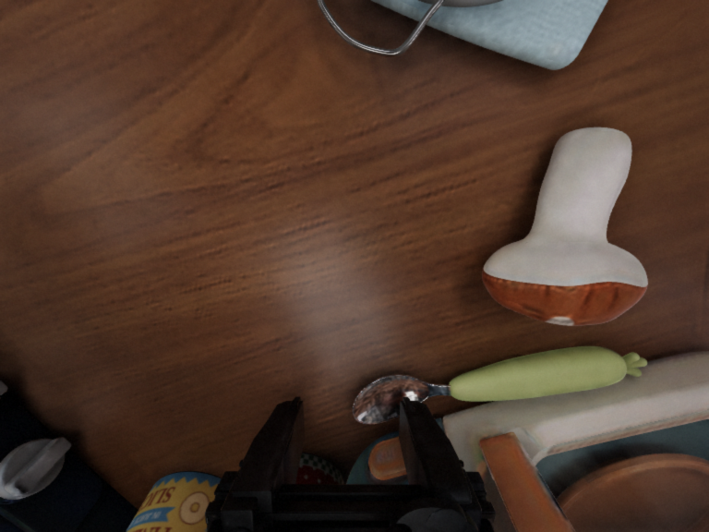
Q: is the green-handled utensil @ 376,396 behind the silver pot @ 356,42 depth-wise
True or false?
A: True
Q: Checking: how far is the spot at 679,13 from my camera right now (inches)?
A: 3.9 inches
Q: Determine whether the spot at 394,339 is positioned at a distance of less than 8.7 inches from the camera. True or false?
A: True
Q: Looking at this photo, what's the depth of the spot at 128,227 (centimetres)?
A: 12.5 centimetres
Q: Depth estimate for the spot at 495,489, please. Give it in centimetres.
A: 12.6 centimetres
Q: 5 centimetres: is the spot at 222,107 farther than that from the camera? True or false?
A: True
